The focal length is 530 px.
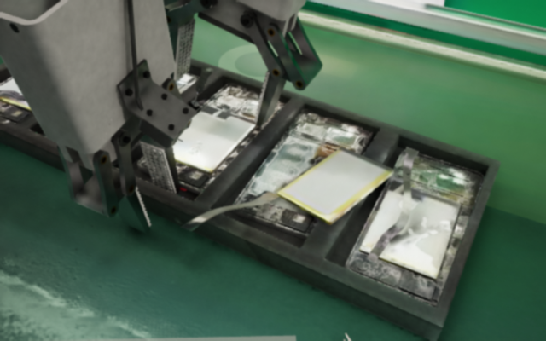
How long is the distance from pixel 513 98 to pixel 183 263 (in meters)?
0.429

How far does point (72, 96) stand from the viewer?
0.284 meters

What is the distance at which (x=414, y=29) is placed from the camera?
700 mm

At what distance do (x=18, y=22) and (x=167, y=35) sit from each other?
11.0cm

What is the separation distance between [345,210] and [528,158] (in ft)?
0.767

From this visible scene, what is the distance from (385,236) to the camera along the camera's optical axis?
40.8 centimetres

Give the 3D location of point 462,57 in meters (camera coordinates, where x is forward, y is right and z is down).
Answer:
(0.660, 0.235, -0.140)

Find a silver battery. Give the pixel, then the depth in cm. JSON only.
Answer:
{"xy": [323, 192], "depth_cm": 43.8}

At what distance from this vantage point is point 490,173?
0.465 metres

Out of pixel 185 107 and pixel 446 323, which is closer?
pixel 185 107

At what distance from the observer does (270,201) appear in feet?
1.417

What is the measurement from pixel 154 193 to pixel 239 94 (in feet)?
0.558

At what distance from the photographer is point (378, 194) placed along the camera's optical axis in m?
0.460

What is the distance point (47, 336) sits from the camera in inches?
14.17

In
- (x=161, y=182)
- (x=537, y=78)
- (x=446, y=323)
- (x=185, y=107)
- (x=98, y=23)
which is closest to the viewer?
(x=98, y=23)

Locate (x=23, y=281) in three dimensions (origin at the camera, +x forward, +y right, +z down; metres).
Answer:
(0.392, -0.184, 0.082)

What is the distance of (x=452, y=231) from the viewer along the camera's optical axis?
0.425 m

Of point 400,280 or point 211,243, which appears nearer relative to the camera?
point 400,280
